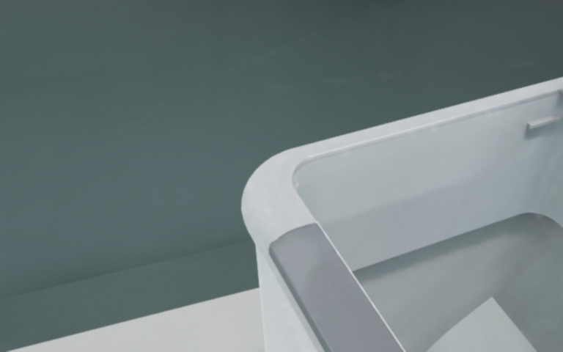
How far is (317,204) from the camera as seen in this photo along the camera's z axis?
34.2 centimetres

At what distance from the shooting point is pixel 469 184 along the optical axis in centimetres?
38.9

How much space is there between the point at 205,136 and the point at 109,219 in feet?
1.453

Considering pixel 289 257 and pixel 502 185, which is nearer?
pixel 289 257

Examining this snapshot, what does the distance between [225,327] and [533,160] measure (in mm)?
368

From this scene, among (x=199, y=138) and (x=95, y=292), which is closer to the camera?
(x=95, y=292)

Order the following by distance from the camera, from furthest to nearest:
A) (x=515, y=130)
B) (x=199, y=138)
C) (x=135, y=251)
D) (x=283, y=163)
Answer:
(x=199, y=138) > (x=135, y=251) > (x=515, y=130) > (x=283, y=163)

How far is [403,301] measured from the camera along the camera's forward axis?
0.455 meters

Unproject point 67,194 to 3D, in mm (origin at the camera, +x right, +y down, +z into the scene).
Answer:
(-609, 53, 1885)

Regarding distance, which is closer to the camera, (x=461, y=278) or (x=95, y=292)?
(x=461, y=278)

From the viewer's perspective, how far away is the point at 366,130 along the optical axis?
335 millimetres

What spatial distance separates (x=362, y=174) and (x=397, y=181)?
0.027 metres

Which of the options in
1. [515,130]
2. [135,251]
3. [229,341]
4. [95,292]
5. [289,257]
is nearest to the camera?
[289,257]

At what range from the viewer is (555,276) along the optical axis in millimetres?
469

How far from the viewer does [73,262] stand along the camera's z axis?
1.697m

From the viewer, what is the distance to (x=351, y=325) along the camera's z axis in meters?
0.245

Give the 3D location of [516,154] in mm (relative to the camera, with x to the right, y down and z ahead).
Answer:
(138, -13, 390)

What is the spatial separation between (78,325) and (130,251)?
247 mm

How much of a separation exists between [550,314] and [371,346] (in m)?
0.296

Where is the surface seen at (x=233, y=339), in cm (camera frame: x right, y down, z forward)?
(-4.7, 16.0, 64.9)

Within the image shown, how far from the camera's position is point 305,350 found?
11.42 inches

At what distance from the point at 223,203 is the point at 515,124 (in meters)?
1.537

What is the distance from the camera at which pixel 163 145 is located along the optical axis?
2.062 m
